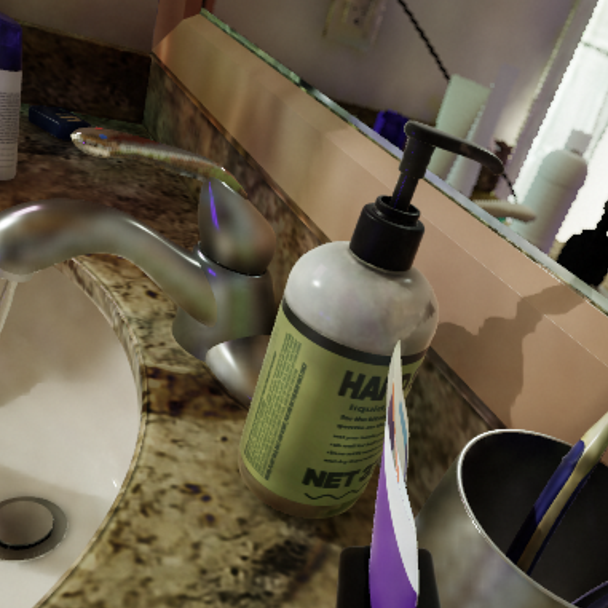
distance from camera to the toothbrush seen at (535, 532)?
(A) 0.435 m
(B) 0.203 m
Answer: (B) 0.203 m
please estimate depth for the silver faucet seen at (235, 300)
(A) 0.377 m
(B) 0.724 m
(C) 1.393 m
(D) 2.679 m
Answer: (A) 0.377 m
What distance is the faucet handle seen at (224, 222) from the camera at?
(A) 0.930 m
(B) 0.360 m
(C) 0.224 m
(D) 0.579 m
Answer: (B) 0.360 m
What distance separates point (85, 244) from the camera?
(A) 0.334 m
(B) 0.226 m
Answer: (A) 0.334 m
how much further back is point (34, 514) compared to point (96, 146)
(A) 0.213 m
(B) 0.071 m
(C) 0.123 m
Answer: (C) 0.123 m
